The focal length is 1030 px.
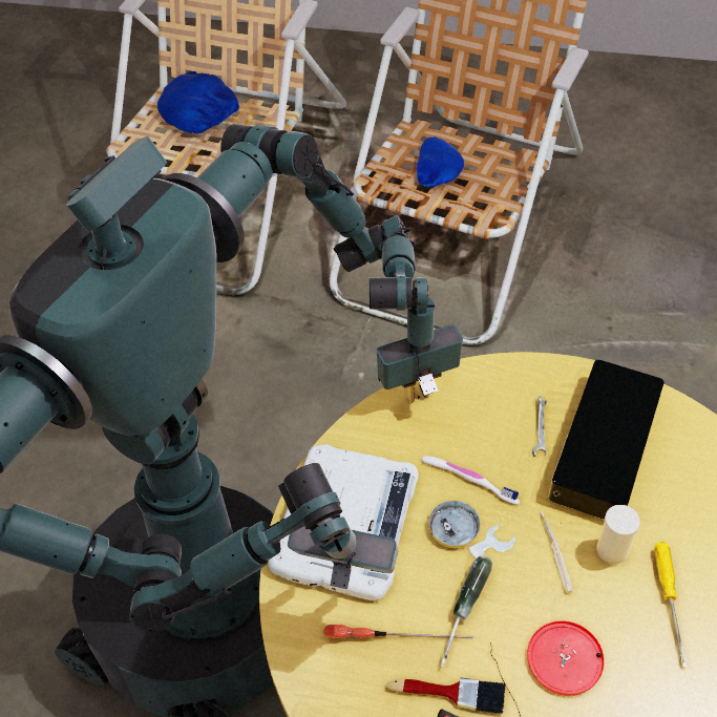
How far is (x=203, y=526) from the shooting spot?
6.405 ft

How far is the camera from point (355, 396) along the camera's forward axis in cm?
290.9

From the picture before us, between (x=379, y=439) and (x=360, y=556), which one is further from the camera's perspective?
(x=379, y=439)

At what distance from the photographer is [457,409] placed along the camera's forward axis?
194.2 centimetres

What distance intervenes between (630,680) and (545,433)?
18.86 inches

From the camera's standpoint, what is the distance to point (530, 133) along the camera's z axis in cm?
306.4

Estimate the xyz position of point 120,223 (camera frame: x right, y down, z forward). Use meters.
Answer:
(-0.347, -0.198, 1.500)

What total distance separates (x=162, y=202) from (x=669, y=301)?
2.015m

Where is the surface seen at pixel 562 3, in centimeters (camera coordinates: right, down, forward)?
(57.2, -99.7, 284.6)

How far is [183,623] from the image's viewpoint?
218.4cm

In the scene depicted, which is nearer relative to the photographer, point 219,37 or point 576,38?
point 576,38

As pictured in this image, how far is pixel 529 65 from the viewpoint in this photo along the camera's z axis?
2969mm

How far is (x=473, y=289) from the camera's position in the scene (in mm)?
3163

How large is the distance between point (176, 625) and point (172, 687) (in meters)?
0.124

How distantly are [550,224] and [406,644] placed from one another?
1992 millimetres

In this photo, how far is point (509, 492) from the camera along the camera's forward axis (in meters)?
1.803

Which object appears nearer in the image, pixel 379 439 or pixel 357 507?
pixel 357 507
